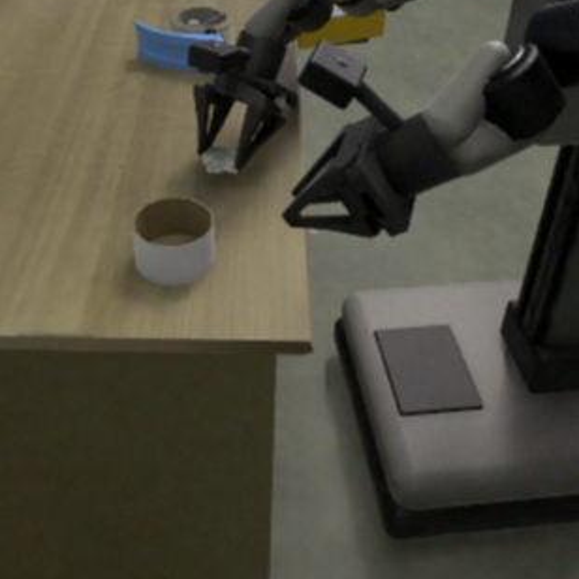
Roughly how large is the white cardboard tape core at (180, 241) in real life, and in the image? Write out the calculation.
Physical size ≈ 7.8 cm
Edges: (133, 241), (214, 241)
Size in the image = 214 − 133 = 81 px
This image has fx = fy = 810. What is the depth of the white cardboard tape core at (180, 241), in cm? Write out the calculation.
Depth = focal length × physical size ÷ size in the image = 810 × 7.8 ÷ 81 = 78.0 cm
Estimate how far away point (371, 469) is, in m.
1.428
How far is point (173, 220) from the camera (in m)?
0.838
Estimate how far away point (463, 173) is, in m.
0.589
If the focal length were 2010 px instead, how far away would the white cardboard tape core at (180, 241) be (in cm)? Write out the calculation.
Depth = focal length × physical size ÷ size in the image = 2010 × 7.8 ÷ 81 = 193.6 cm
